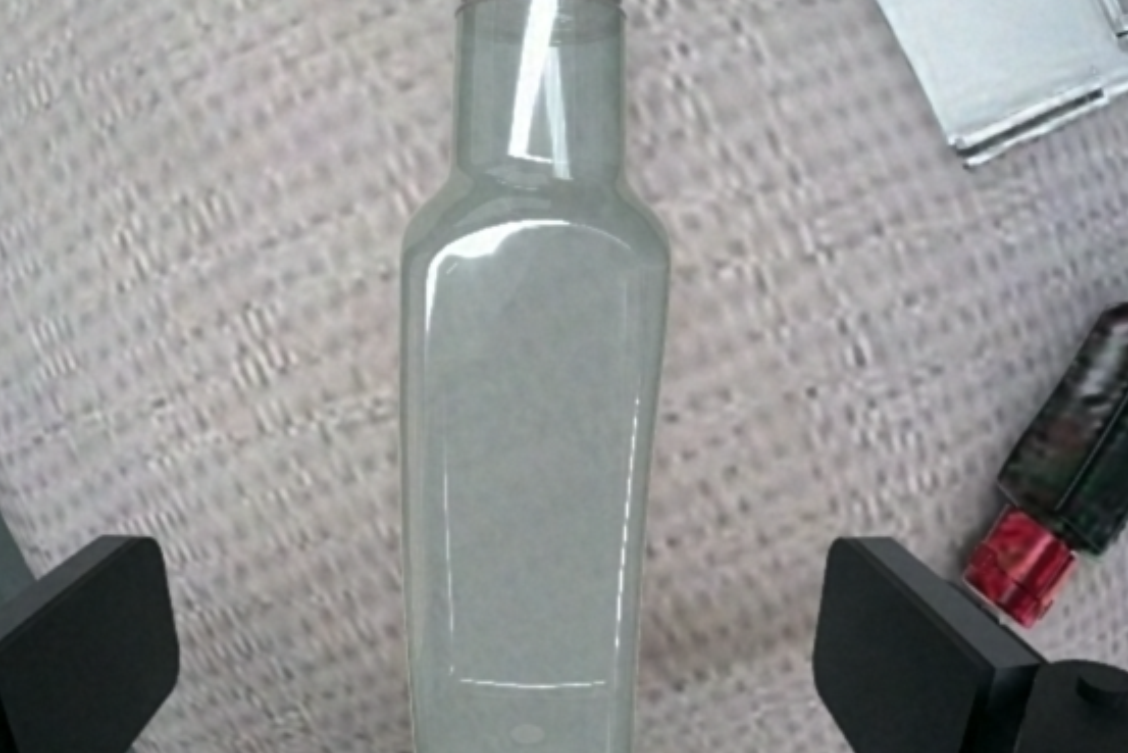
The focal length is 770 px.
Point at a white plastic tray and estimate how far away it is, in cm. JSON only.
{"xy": [959, 3], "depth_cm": 17.5}
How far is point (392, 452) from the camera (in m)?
0.217
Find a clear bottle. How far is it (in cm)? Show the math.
Position in the image: (527, 637)
Endpoints: (397, 378), (662, 378)
Size in pixels = 662 - 397 = 265 px
Real size ~ 5.4 cm
Distance = focal length * real size / size in pixels = 770 * 5.4 / 265 = 15.7 cm
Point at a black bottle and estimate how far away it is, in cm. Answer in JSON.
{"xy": [1088, 423], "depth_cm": 18.4}
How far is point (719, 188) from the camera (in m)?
0.196
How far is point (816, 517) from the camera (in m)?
0.221
